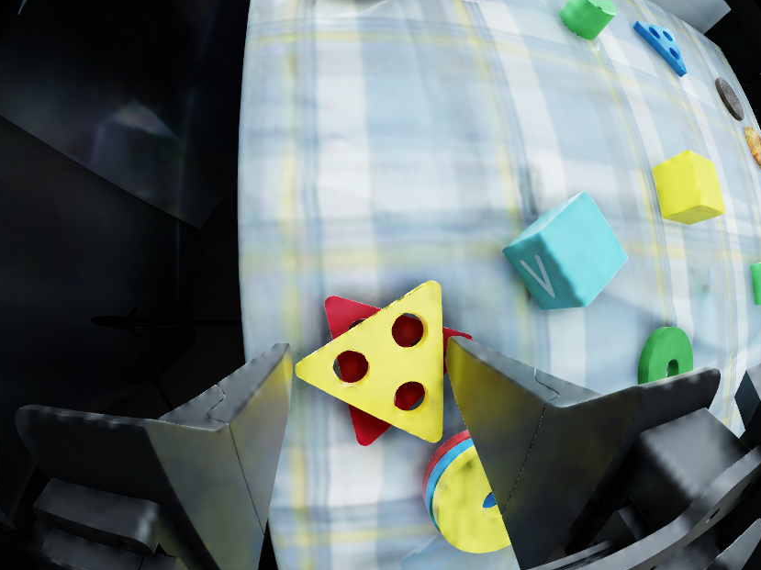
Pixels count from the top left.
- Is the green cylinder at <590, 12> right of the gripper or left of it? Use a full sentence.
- The lateral correction needed for the green cylinder at <590, 12> is to the right.
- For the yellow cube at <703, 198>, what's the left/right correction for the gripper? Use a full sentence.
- The lateral move that lines the hand up with the yellow cube at <703, 198> is 0.165 meters to the right.
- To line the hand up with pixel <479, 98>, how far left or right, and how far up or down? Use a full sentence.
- To face pixel <479, 98> head-on, the hand should translate 0.055 meters to the right and 0.094 meters up.
